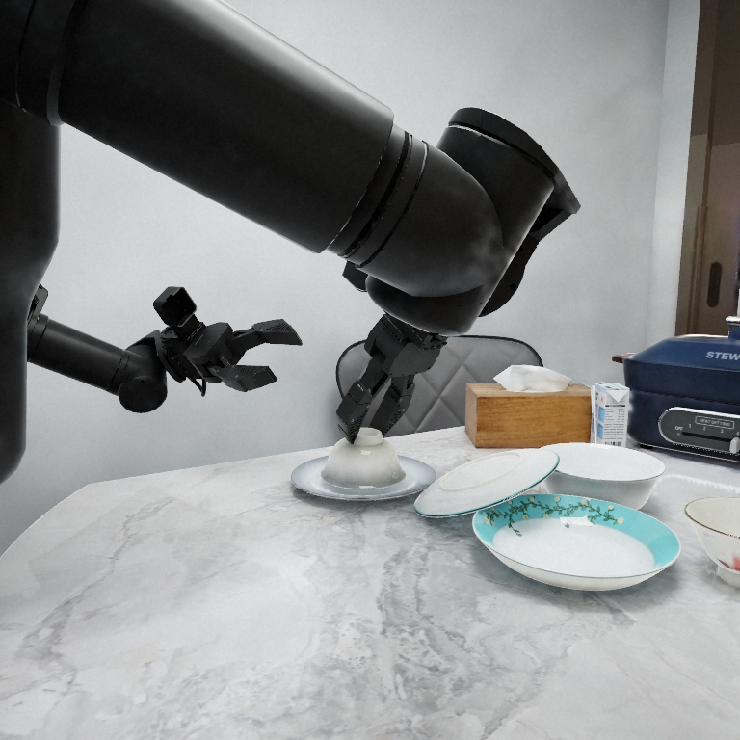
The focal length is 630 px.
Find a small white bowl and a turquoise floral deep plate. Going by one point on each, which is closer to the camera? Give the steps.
Small white bowl: pixel (370, 448), depth ≈ 84.2 cm
Turquoise floral deep plate: pixel (616, 554), depth ≈ 65.2 cm
Comparison: 65.2 < 84.2
Closer to the camera: turquoise floral deep plate
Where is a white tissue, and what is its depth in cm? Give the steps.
Position in the image: (525, 377)
Opposite edges: (494, 377), (572, 379)
Apparent size = √((572 − 494)² + (379 − 377)²) = 78 px
Physical size ≈ 13.3 cm
Distance = focal length × physical size ÷ apparent size = 630 × 13.3 ÷ 78 = 107.4 cm
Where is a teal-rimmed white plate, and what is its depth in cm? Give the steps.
Position in the image: (480, 480)
Opposite edges: (414, 506), (559, 457)
Apparent size = √((559 − 414)² + (506 − 457)²) = 153 px
Physical size ≈ 18.6 cm
Distance = focal length × physical size ÷ apparent size = 630 × 18.6 ÷ 153 = 76.6 cm
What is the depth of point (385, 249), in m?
0.318
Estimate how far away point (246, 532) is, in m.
0.722
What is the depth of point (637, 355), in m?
1.052
